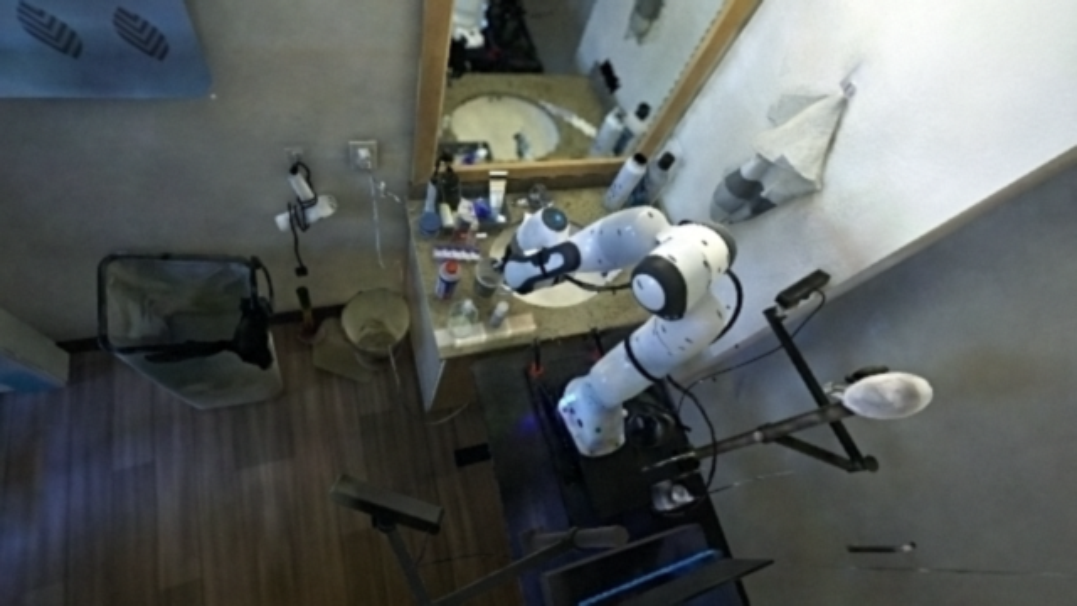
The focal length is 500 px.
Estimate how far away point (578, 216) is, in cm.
178.6
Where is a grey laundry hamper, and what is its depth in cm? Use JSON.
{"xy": [206, 357], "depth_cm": 153.3}
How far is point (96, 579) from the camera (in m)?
1.673
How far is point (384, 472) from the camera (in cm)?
204.5
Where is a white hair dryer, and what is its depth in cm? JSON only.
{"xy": [313, 206], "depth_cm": 147.8}
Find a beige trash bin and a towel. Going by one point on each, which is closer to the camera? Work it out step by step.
Beige trash bin: pixel (362, 322), depth ≈ 215.2 cm
Towel: pixel (749, 192), depth ≈ 139.7 cm
Comparison: 139.7 < 215.2
Closer to the camera: towel
